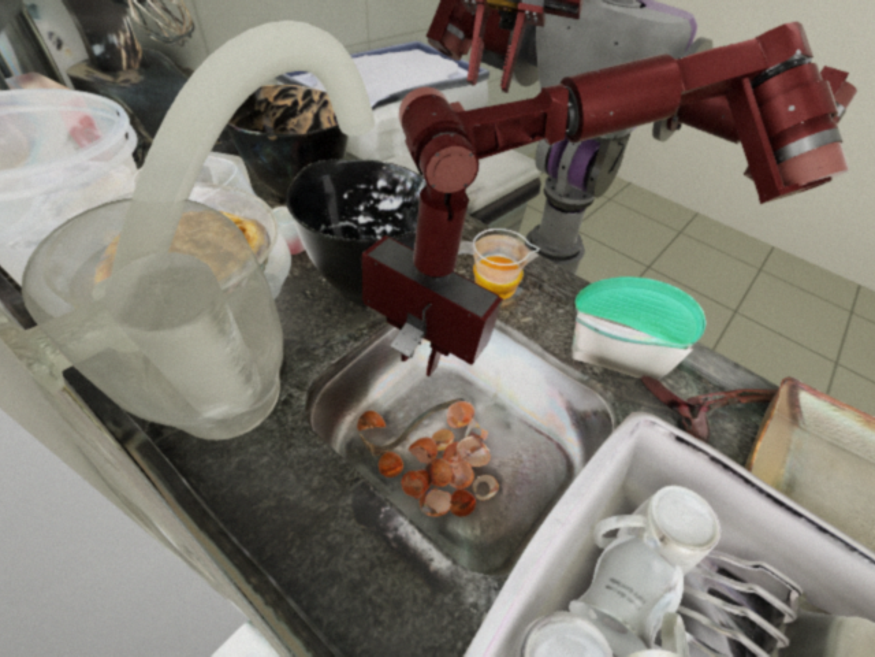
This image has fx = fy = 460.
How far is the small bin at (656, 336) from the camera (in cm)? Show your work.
Real size ≈ 16.6 cm
Edges: (575, 319), (701, 335)
Size in the image = sqrt((701 - 575)^2 + (335 - 319)^2) = 127 px
Depth = focal length * real size / size in the image = 460 * 16.6 / 127 = 60.1 cm
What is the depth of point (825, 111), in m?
0.443
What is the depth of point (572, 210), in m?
1.100
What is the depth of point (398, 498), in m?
0.709
